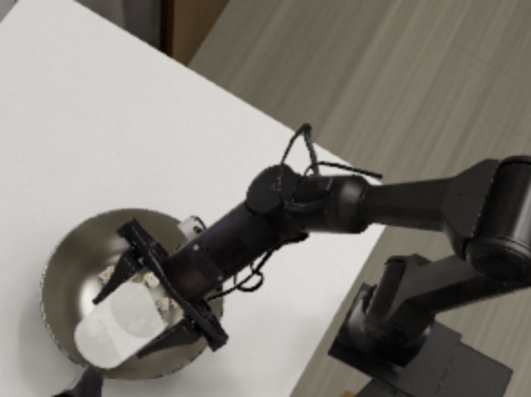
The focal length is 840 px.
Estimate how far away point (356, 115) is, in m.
2.078
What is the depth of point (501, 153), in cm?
213.0
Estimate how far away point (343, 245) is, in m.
1.178
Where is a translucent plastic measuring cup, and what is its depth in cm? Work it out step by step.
Location: (98, 336)
Edge pixels: (81, 353), (152, 300)
Apparent size = sqrt((152 - 81)^2 + (353 - 300)^2) = 89 px
True size: about 9.5 cm
Depth = focal length * true size / apparent size = 840 * 9.5 / 89 = 89.7 cm
